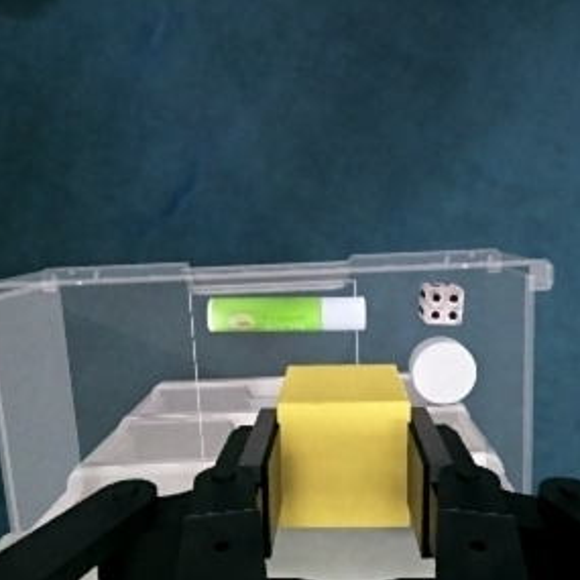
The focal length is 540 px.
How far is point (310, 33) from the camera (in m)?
0.35
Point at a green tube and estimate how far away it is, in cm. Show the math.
Position in the image: (269, 318)
Edges: (207, 314), (321, 314)
Size in pixels = 321 − 207 = 114 px
Actual size ≈ 4.8 cm
Distance from the camera = focal length × actual size / size in pixels = 540 × 4.8 / 114 = 22.7 cm
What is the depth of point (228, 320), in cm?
23.0
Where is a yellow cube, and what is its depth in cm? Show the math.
Position in the image: (340, 460)
Edges: (343, 364), (343, 527)
Size in pixels = 527 − 364 = 163 px
Actual size ≈ 4.6 cm
Distance from the camera = focal length × actual size / size in pixels = 540 × 4.6 / 163 = 15.2 cm
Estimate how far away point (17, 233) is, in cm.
37.3
